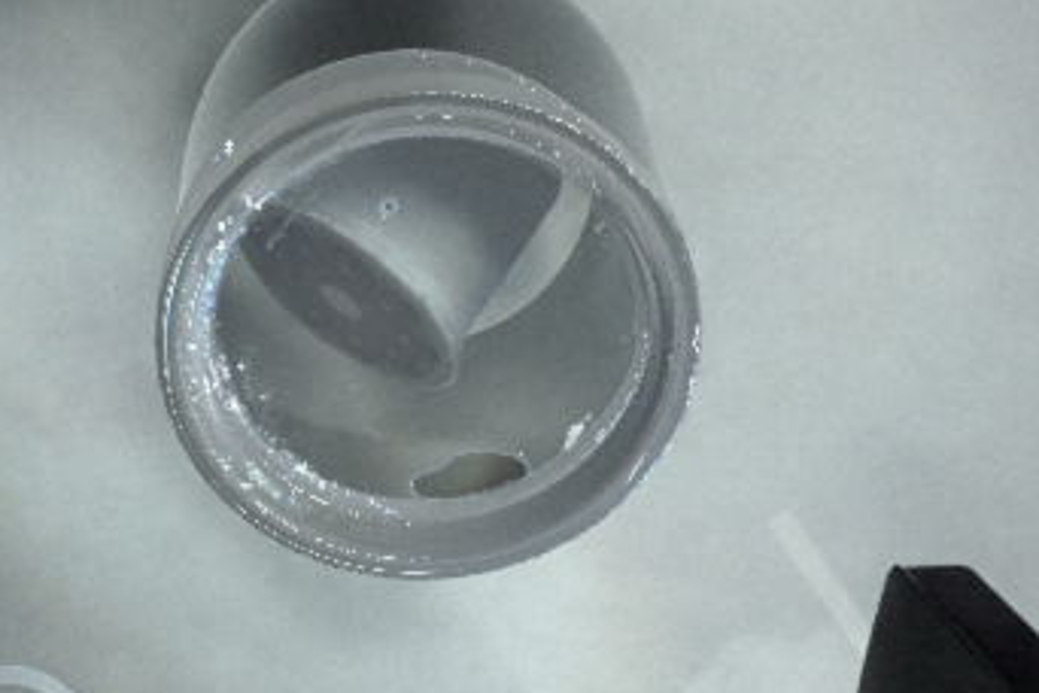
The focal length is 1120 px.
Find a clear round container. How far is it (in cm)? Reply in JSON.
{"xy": [375, 341], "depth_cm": 16.7}
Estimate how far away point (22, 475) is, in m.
0.313
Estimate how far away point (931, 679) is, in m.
0.093
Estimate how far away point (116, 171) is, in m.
0.263
